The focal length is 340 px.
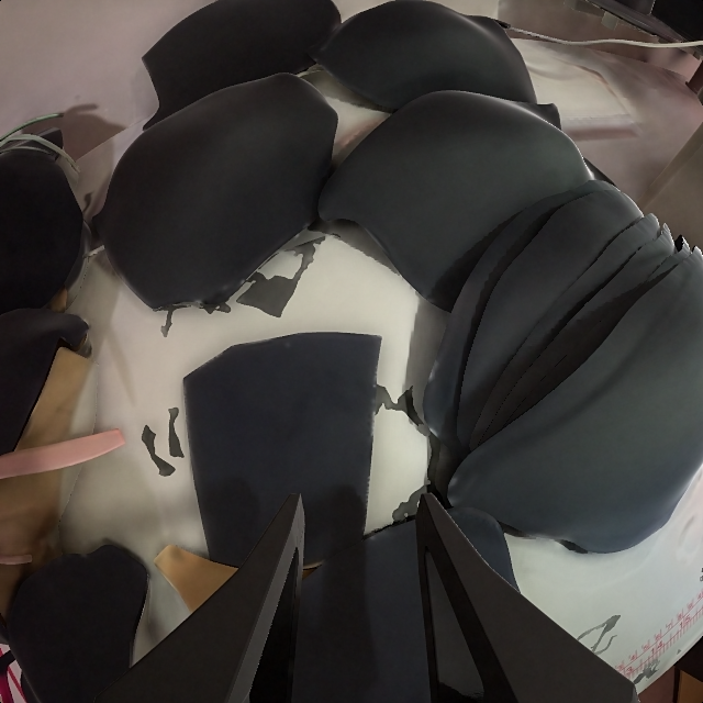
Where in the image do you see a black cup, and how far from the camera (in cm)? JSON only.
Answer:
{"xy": [252, 183], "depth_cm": 13.2}

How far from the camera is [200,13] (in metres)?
0.14

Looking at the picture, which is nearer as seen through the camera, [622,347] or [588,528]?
[622,347]

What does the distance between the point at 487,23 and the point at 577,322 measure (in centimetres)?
24.7

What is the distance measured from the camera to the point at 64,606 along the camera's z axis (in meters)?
0.08

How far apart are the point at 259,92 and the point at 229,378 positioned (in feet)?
0.50

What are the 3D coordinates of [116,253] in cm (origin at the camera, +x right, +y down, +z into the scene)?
(-12.7, -5.3, 15.0)

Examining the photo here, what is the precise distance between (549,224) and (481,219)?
0.101 ft

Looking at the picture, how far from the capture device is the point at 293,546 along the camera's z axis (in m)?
0.07

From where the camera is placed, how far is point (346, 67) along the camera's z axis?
168 millimetres

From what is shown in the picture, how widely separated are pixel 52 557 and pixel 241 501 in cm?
13.2

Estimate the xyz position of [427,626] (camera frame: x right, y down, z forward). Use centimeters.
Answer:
(2.1, 7.5, 7.1)

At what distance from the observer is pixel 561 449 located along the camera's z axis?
93 millimetres

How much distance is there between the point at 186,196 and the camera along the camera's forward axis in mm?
130

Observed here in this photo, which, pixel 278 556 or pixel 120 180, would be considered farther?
pixel 120 180

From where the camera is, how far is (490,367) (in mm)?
115

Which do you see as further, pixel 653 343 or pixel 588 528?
pixel 588 528

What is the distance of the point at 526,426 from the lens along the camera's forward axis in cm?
9.4
